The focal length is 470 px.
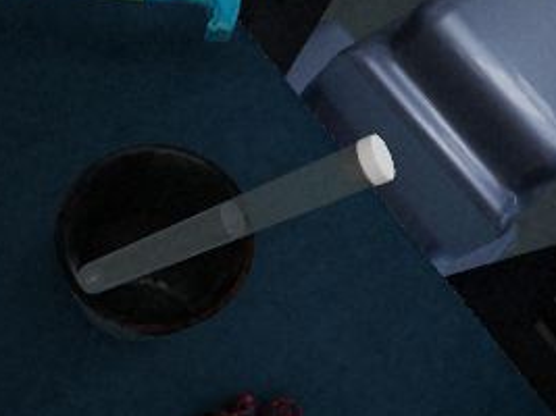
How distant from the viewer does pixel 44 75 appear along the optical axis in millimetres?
313

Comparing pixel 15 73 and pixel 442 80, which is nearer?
pixel 15 73

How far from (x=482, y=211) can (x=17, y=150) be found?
424 mm

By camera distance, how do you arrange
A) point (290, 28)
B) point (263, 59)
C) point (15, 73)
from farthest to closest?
point (290, 28)
point (263, 59)
point (15, 73)

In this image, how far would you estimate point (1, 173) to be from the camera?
0.930ft

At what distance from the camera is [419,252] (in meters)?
0.37

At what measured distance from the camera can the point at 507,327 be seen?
0.41 metres

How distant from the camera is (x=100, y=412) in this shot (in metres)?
0.26

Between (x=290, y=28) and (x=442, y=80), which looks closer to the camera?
(x=442, y=80)

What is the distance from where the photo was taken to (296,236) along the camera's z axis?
338 millimetres

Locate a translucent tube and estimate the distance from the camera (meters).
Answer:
(250,206), 0.201 meters

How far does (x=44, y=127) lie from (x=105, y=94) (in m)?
0.05

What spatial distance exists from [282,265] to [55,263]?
0.14m

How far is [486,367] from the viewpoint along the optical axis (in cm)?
35.6

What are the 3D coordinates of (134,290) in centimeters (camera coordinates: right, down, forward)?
(-8.8, 5.1, 28.4)

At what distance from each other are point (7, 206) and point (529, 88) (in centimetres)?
44.0

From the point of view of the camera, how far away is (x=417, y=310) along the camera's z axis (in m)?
0.35

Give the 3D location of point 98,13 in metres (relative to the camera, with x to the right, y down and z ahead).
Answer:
(-0.132, -0.144, 0.342)
